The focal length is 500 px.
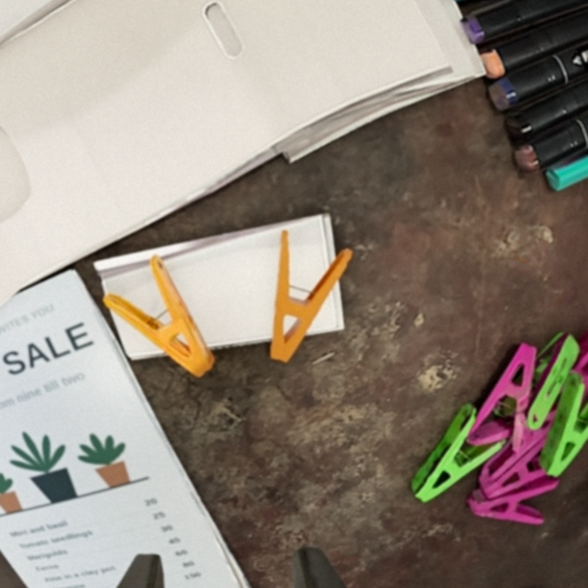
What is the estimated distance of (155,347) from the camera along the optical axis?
0.229m

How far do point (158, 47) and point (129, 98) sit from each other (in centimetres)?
2.6

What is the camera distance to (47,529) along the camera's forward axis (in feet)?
0.829

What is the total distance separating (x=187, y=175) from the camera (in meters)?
0.208

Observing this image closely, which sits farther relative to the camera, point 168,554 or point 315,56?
point 168,554

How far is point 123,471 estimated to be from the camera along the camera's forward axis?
0.803 feet

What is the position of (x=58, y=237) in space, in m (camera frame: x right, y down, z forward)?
(-0.106, -0.026, 0.210)

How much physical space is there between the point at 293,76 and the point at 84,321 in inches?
5.85

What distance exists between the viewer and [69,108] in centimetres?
19.7

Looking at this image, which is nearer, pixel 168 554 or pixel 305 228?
pixel 305 228

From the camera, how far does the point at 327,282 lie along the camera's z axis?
0.213 m

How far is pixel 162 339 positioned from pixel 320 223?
0.283ft

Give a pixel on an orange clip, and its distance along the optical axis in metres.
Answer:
(283, 307), 0.214 metres

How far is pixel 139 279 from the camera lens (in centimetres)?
22.2

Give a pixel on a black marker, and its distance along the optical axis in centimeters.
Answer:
[554, 3], 19.6 centimeters

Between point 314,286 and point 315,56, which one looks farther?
point 314,286

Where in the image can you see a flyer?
(85, 483)

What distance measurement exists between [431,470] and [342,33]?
0.707 ft

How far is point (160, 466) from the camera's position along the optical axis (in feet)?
0.804

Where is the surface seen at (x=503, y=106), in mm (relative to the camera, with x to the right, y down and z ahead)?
(100, -85, 211)
